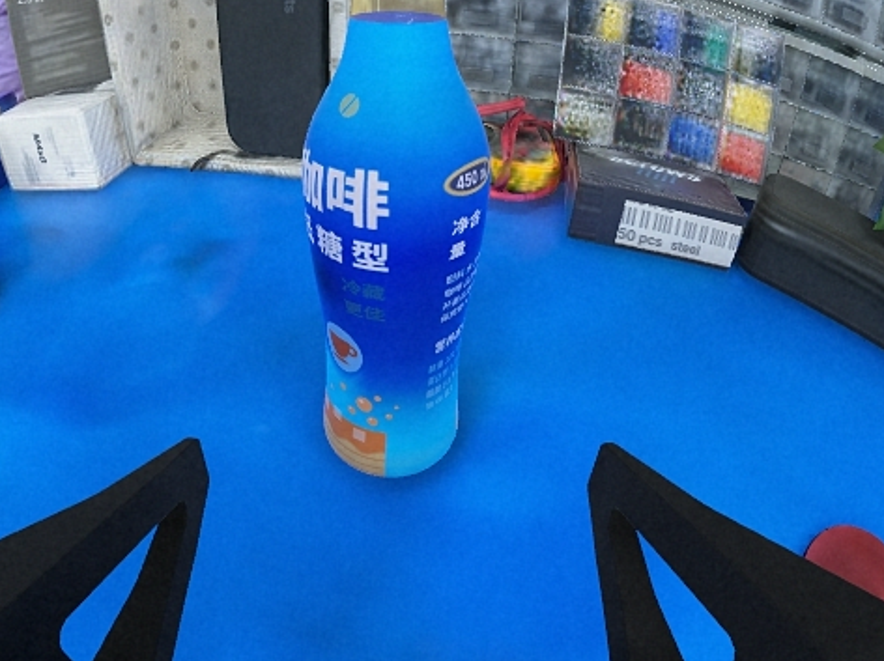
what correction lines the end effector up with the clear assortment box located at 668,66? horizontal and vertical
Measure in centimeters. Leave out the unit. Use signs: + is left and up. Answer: (-21.2, 9.2)
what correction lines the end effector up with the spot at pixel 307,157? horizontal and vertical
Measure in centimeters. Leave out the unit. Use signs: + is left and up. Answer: (2.9, 5.0)
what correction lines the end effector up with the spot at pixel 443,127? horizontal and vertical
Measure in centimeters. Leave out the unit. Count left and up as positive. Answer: (-1.0, 6.2)
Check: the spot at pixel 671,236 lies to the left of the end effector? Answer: no
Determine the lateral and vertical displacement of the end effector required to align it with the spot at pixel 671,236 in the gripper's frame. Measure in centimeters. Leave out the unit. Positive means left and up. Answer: (-20.9, -3.5)
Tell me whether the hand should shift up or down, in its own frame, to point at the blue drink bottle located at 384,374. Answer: down
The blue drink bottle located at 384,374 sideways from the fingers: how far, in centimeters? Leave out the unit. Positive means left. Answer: 0.5
